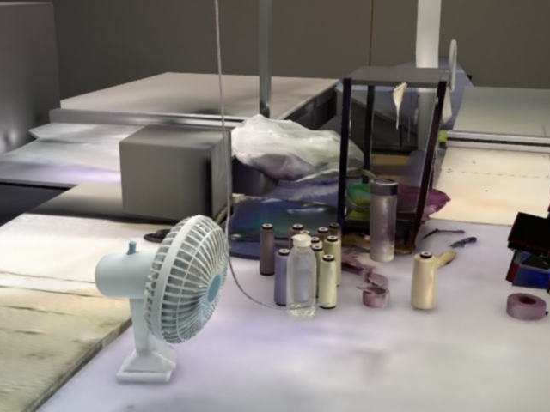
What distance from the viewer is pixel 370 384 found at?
1424 millimetres

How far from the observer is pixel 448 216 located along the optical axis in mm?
2432

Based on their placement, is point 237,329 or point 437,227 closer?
point 237,329

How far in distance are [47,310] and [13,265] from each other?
0.316 metres

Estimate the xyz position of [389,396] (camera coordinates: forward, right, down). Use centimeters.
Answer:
(138.6, 20.6, 34.2)

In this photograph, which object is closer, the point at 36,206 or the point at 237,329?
the point at 237,329

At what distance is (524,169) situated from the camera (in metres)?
3.036

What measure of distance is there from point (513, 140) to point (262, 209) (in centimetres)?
140.1

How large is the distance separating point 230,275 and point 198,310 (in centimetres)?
62.4

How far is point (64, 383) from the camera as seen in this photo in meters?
1.415

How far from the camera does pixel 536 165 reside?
310.7 cm

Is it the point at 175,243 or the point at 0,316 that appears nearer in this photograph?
the point at 175,243

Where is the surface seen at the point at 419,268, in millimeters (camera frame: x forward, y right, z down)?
(1714, 322, 138)

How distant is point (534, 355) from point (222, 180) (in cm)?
113.4

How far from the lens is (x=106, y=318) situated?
163.7cm

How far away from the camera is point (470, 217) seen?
242.4 centimetres

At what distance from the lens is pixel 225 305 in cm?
176.4

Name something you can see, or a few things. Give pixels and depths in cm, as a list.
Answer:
- cream thread cone (423, 285): 172.0 cm
- white desk fan (191, 260): 128.2 cm
- black rack (374, 136): 204.1 cm
- dark-lidded bottle (386, 227): 200.5 cm
- clear plastic bottle (307, 263): 164.8 cm
